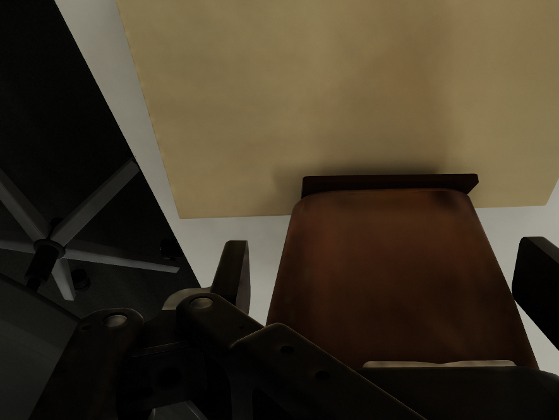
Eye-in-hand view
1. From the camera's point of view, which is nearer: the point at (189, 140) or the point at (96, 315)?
point at (96, 315)
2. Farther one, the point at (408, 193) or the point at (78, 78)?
point at (78, 78)
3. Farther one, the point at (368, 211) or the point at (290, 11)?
point at (368, 211)
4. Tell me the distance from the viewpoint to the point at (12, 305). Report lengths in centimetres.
84.6
